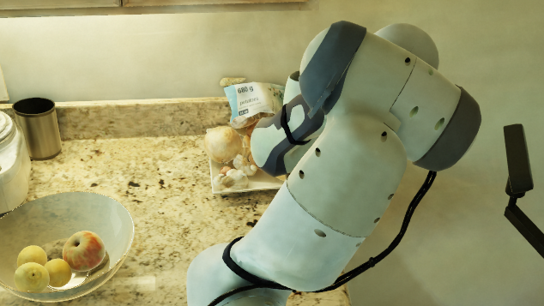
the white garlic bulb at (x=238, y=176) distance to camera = 1.7 m
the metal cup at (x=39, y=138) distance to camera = 1.8 m
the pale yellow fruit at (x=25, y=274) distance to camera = 1.4 m
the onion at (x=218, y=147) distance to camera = 1.7 m
